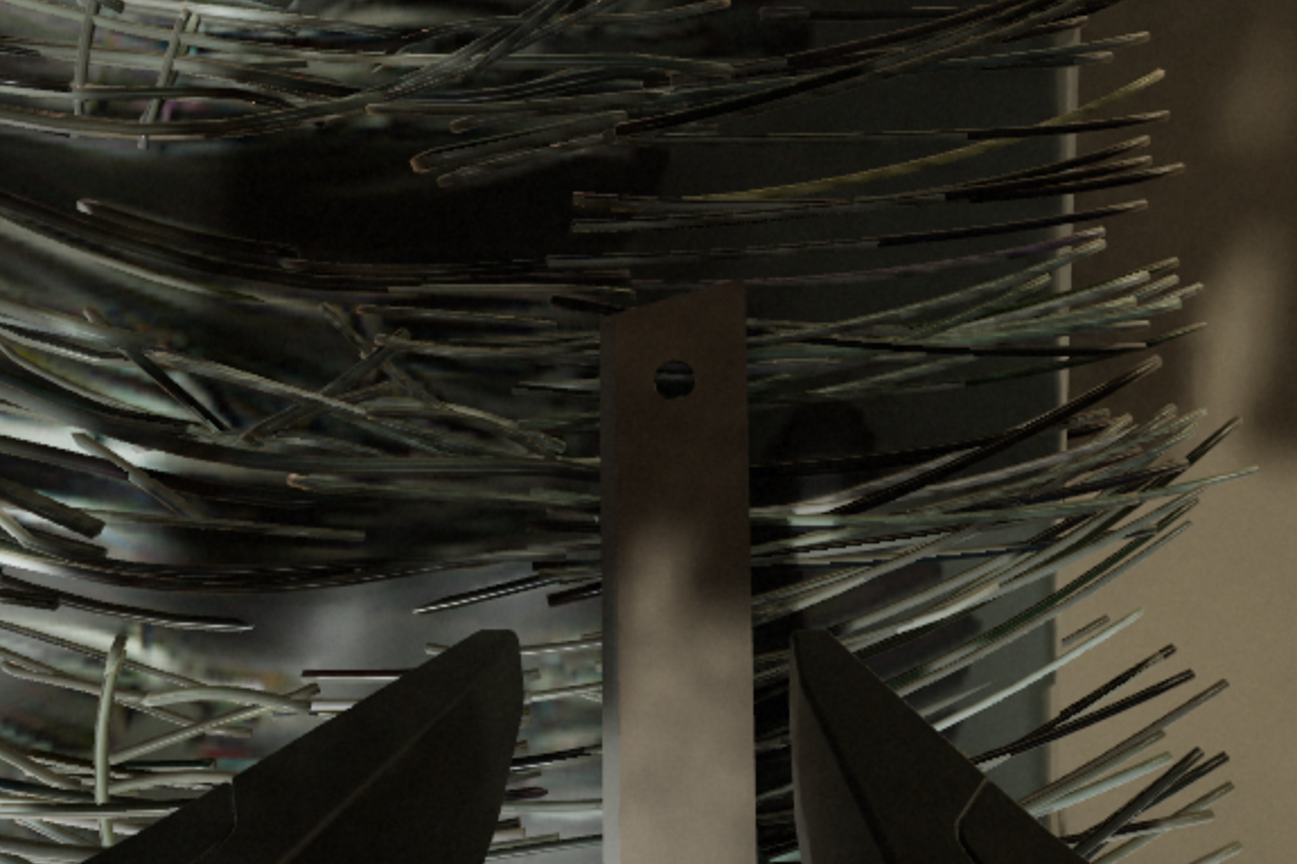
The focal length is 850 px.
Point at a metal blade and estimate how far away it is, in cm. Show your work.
Pixel: (650, 454)
Edge pixels: (602, 702), (753, 701)
Size in pixels = √((753 - 602)² + (702 - 701)²) = 151 px
Real size ≈ 1.8 cm
Depth = focal length × real size / size in pixels = 850 × 1.8 / 151 = 10.1 cm
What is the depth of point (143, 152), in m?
0.128
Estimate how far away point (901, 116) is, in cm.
13.2
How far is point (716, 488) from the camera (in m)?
0.105
